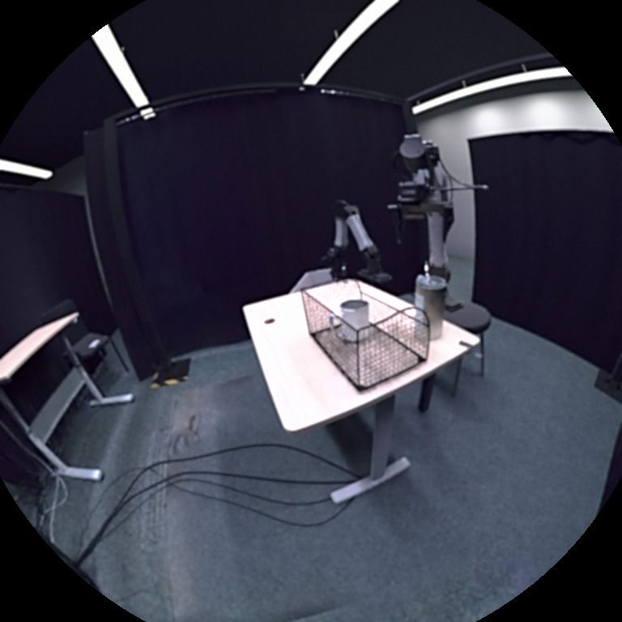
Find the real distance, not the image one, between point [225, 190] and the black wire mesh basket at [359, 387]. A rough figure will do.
1.8m.

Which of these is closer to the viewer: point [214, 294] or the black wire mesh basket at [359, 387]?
The black wire mesh basket at [359, 387].

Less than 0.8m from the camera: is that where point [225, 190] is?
No.

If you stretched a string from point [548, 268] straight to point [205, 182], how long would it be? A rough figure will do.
2.7m.

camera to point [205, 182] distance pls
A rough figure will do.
1.6m.

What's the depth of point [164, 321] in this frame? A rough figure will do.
1.9m.

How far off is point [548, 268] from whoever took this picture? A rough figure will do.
1.2m.

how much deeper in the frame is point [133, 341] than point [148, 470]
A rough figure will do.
0.7m.

